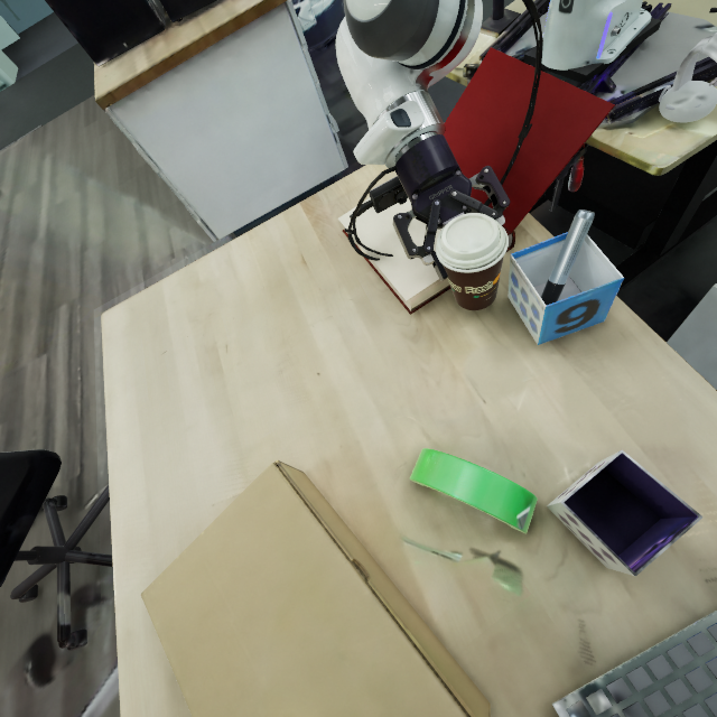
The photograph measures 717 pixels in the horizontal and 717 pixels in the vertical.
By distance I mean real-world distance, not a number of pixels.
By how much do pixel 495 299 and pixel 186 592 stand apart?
0.546m

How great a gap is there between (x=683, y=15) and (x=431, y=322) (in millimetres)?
958

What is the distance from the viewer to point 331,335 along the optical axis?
0.635 m

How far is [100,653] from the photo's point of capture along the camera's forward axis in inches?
54.82

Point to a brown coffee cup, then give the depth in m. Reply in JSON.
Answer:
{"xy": [463, 282], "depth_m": 0.504}

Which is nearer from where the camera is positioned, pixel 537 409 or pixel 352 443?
pixel 537 409

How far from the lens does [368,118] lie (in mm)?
509

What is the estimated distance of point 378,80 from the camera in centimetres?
47.7

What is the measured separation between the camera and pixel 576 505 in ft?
1.415

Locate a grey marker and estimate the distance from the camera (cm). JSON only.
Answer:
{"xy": [580, 220], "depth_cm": 45.8}

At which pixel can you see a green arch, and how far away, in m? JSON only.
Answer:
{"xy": [478, 483], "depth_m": 0.408}

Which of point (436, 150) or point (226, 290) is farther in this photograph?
point (226, 290)

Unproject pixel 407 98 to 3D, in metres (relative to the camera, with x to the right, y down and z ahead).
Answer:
(0.059, -0.317, 0.471)

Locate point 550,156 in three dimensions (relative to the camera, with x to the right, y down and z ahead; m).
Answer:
(0.265, -0.279, 0.534)

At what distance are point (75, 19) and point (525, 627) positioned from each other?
220.9cm

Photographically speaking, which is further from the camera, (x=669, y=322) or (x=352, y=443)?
(x=669, y=322)

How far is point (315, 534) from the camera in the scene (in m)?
0.419

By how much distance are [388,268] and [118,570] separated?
0.603m

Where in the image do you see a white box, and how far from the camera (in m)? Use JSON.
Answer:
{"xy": [629, 517], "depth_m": 0.413}

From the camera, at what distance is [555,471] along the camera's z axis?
0.454 metres

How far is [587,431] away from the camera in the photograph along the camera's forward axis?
46.3cm
